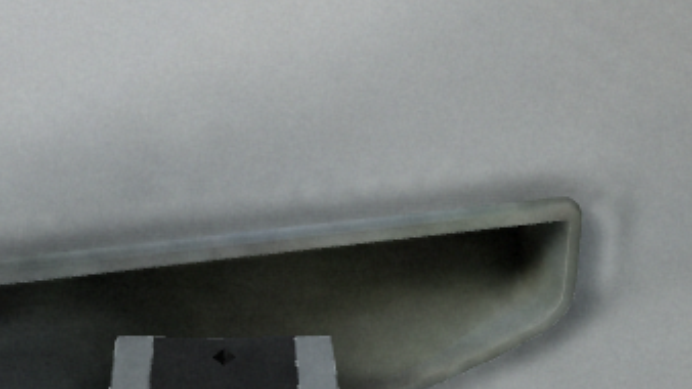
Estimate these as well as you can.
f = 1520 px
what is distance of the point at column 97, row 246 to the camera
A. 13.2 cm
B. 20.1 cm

B

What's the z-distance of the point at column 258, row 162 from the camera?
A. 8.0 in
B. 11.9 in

A

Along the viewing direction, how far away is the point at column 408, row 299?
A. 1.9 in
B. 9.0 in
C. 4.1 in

B

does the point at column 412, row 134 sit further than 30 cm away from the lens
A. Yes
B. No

B

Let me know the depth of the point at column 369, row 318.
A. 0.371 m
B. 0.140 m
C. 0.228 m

C

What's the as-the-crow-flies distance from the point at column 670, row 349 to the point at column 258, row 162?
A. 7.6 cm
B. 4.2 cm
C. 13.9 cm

A

